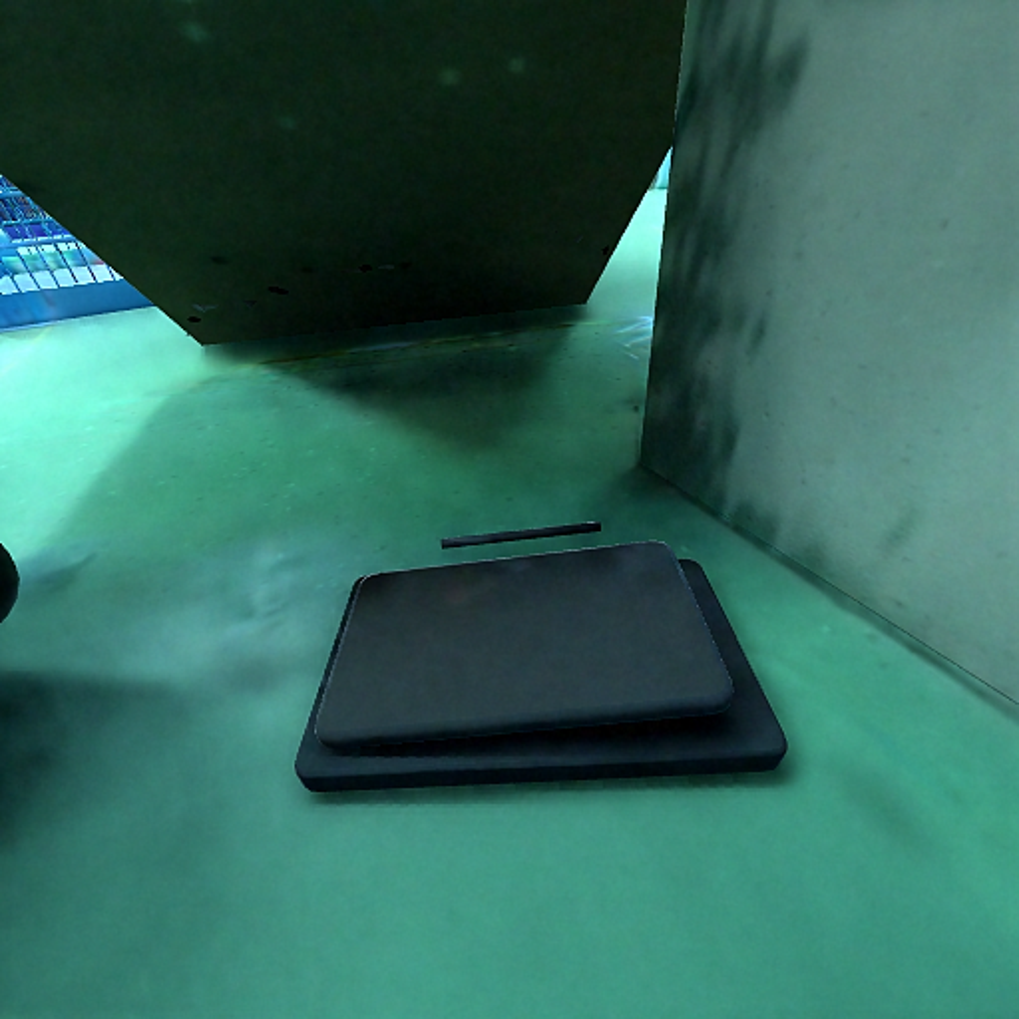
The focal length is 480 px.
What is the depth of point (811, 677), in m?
0.201
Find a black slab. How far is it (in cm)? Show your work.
Position in the image: (405, 667)
Edge pixels: (324, 674), (745, 654)
Apparent size = sqrt((745 - 324)**2 + (674 - 654)**2) = 421 px
True size ~ 17.0 cm
Distance from the camera = focal length * true size / apparent size = 480 * 17.0 / 421 = 19.4 cm
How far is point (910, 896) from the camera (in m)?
0.142
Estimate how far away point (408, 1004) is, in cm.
12.9
